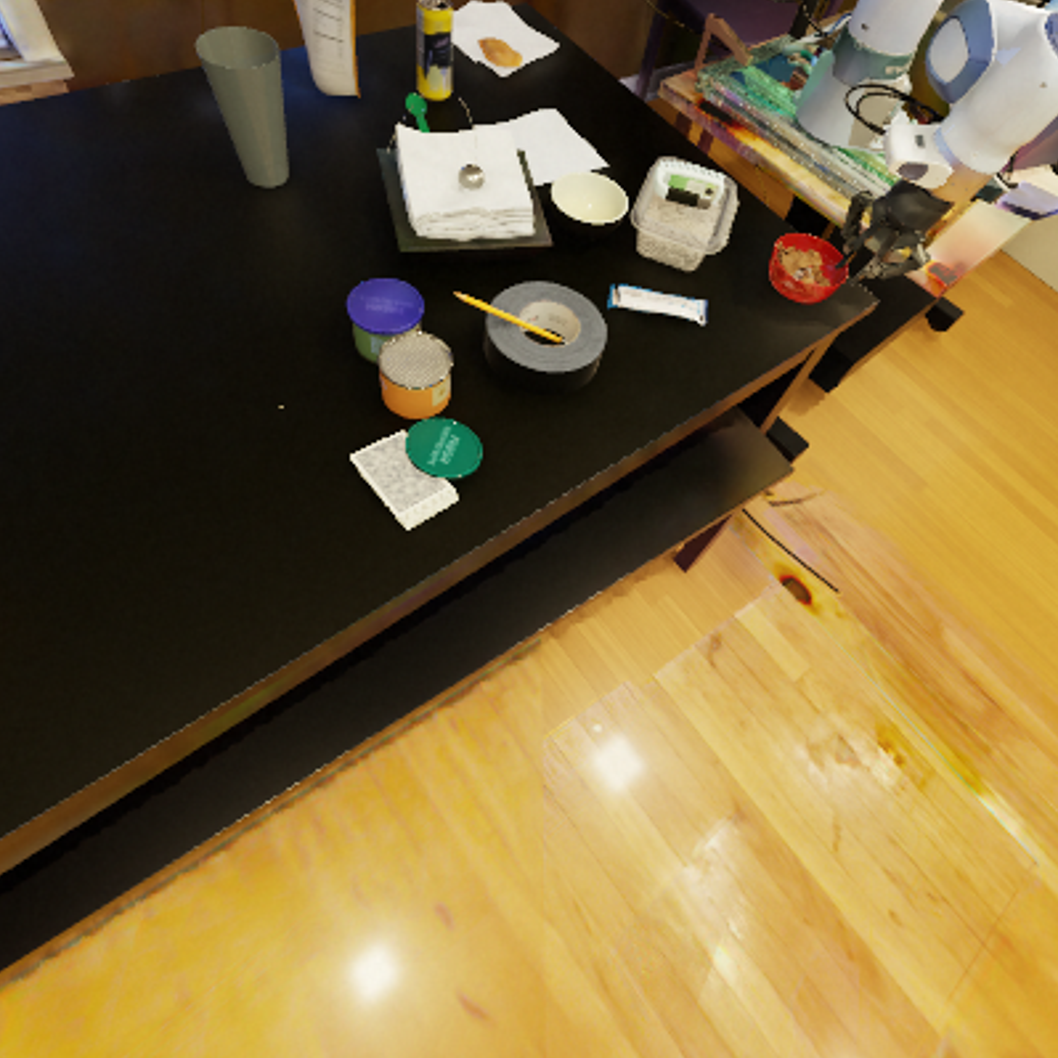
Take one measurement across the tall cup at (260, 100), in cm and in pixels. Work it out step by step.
True span ≈ 8.2 cm
Edge pixels: (223, 115), (282, 92)
Span in the image = √((282 − 223)² + (115 − 92)²) = 63 px
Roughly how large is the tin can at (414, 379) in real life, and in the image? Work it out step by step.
True span ≈ 10.5 cm
Edge pixels: (414, 332), (414, 421)
Span in the image = 421 − 332 = 89 px
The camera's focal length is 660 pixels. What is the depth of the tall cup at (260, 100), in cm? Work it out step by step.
Depth = focal length × true span ÷ span in the image = 660 × 8.2 ÷ 63 = 85.9 cm
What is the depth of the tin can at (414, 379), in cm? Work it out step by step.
Depth = focal length × true span ÷ span in the image = 660 × 10.5 ÷ 89 = 77.9 cm
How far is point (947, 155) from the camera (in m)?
0.76
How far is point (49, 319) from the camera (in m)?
0.78
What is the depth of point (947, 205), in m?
0.81
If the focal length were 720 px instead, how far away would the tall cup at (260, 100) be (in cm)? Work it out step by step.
Depth = focal length × true span ÷ span in the image = 720 × 8.2 ÷ 63 = 93.7 cm
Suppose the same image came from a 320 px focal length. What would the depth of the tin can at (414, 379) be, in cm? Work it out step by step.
Depth = focal length × true span ÷ span in the image = 320 × 10.5 ÷ 89 = 37.8 cm
